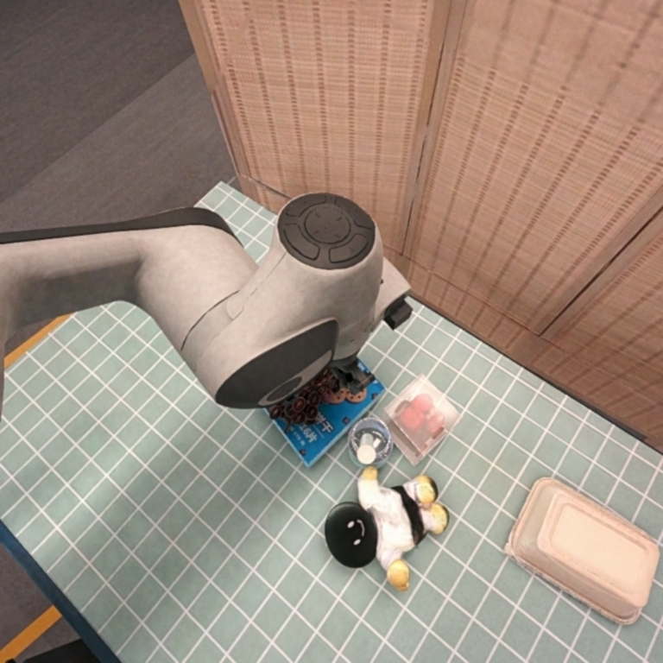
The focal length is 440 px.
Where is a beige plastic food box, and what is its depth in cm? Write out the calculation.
Position in the image: (574, 539)
Endpoints: (565, 587), (609, 513)
Size in pixels = sqrt((609 - 565)**2 + (587 - 513)**2) = 86 px
Real size ~ 12.3 cm
Depth = focal length * real size / size in pixels = 440 * 12.3 / 86 = 62.9 cm
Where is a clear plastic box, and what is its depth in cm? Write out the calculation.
Position in the image: (413, 419)
Endpoints: (395, 395), (439, 441)
Size in pixels = sqrt((439 - 395)**2 + (441 - 395)**2) = 64 px
Real size ~ 8.5 cm
Depth = focal length * real size / size in pixels = 440 * 8.5 / 64 = 58.4 cm
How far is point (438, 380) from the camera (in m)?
0.731
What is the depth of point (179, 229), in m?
0.337
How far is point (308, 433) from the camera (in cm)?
65.4
